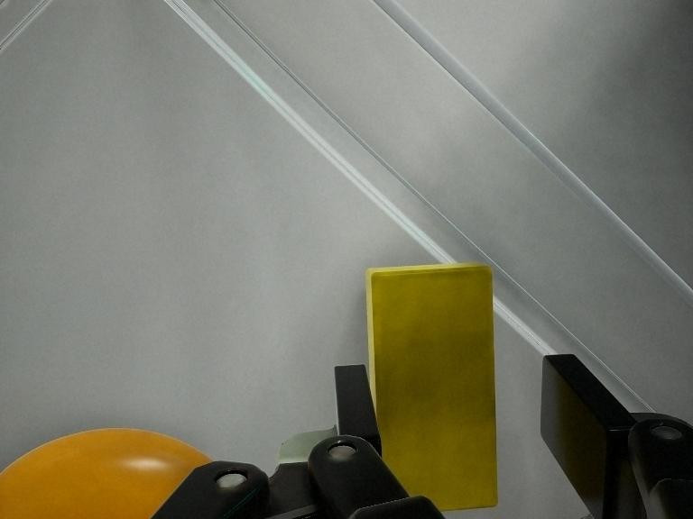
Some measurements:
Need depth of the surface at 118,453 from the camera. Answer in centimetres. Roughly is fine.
I'd estimate 17cm.

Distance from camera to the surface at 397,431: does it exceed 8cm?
yes

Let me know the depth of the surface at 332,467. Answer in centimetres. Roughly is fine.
Depth: 11cm.

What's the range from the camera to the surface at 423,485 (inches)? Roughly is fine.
That's 7in.

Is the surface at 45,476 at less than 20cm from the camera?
yes

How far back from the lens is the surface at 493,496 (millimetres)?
I'd say 173mm.

